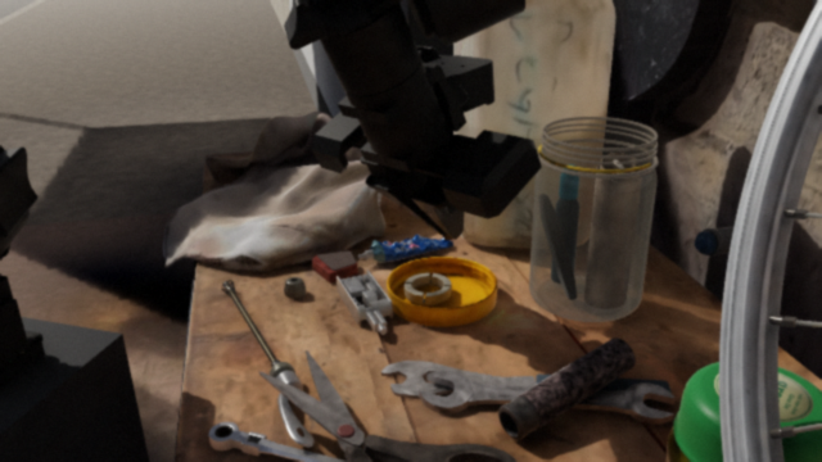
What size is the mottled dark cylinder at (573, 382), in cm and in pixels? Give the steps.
True size: about 10.0 cm
Endpoints: (503, 427), (630, 348)
Size in the image = sqrt((630 - 503)^2 + (427 - 348)^2) = 150 px
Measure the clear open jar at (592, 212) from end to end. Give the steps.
True size: about 16.5 cm
Endpoints: (580, 320), (603, 116)
Size in the image = sqrt((603 - 580)^2 + (320 - 116)^2) = 205 px
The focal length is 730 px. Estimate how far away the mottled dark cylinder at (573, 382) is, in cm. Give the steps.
Distance = focal length * true size / size in the image = 730 * 10.0 / 150 = 48.7 cm
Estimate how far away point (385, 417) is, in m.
0.473
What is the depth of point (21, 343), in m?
0.519
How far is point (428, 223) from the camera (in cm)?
58.2
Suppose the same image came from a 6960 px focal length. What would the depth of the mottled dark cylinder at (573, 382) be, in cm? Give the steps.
Distance = focal length * true size / size in the image = 6960 * 10.0 / 150 = 464.0 cm
